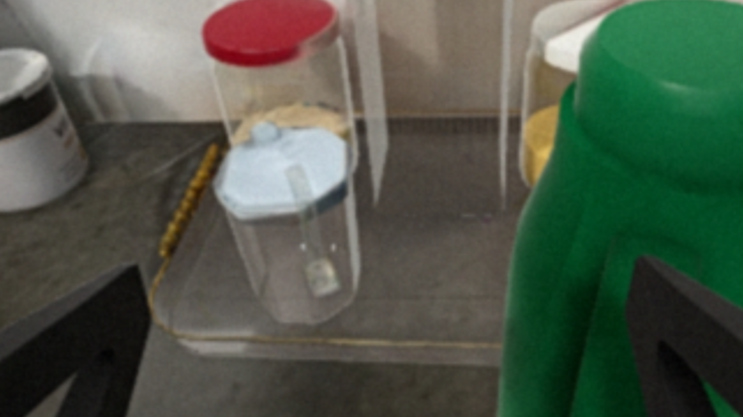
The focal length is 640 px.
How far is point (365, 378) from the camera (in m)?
0.386
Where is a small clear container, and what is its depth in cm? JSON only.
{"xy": [303, 284], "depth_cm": 38.9}
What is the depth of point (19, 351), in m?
0.081
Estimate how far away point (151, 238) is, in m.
0.498
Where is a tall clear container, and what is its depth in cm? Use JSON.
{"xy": [432, 58], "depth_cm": 41.1}
